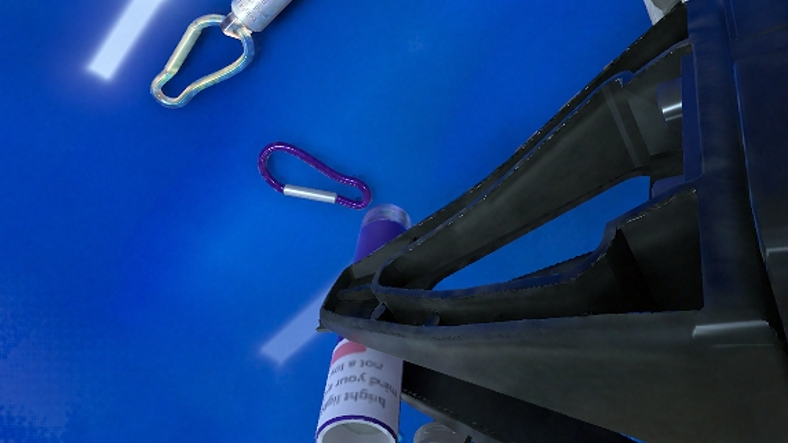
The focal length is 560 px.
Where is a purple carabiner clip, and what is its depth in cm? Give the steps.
Location: (267, 175)
Edge pixels: (259, 155), (364, 207)
Span in pixels = √((364 − 259)² + (207 − 155)²) = 117 px
True span ≈ 4.6 cm
Depth = focal length × true span / span in pixels = 560 × 4.6 / 117 = 22.0 cm
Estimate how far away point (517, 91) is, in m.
0.206
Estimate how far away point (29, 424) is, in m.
0.315
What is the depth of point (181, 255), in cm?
25.1
